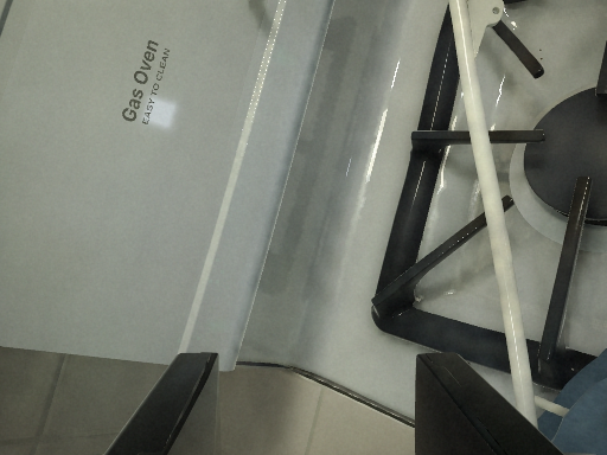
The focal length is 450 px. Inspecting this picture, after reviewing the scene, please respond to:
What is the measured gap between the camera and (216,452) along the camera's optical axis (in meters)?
0.076

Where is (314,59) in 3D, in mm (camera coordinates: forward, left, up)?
(244, -6, 90)

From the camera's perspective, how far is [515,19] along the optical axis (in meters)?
0.321

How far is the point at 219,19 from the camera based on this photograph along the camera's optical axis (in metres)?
0.216

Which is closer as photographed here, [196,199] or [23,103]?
[23,103]

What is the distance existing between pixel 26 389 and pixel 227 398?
13.9 cm

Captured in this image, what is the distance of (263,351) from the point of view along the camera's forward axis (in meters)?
0.314

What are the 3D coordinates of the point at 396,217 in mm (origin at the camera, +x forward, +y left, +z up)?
(318, -65, 7)

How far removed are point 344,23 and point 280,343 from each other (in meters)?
0.237

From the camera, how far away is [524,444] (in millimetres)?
48

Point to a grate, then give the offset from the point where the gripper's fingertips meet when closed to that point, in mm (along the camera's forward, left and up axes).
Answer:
(403, 315), offset (218, -64, -26)

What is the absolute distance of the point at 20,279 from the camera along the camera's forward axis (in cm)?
17.9

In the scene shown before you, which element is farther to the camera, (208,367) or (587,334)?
(587,334)

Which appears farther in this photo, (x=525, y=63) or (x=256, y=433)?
(x=256, y=433)

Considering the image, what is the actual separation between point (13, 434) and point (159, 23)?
26.9 centimetres

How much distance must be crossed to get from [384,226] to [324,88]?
109 mm

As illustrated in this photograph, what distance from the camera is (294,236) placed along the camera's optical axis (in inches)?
12.66

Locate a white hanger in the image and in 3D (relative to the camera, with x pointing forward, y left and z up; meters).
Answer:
[468,38], at (0.197, -0.072, 0.082)

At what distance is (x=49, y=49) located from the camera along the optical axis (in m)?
0.181
